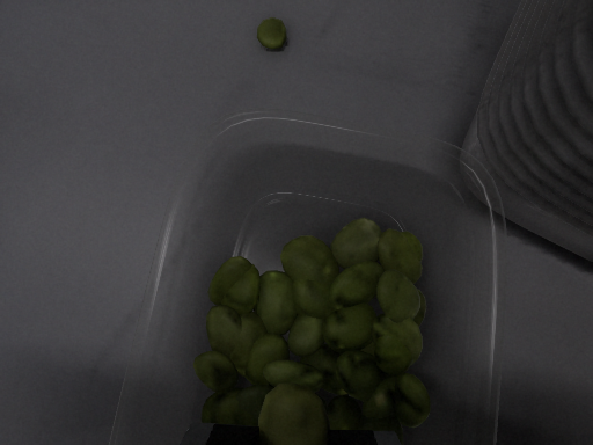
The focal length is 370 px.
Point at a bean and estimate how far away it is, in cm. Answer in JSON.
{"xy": [273, 290], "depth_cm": 14.7}
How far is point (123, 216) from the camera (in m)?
0.158
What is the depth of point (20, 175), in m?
0.158
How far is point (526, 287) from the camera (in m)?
0.164
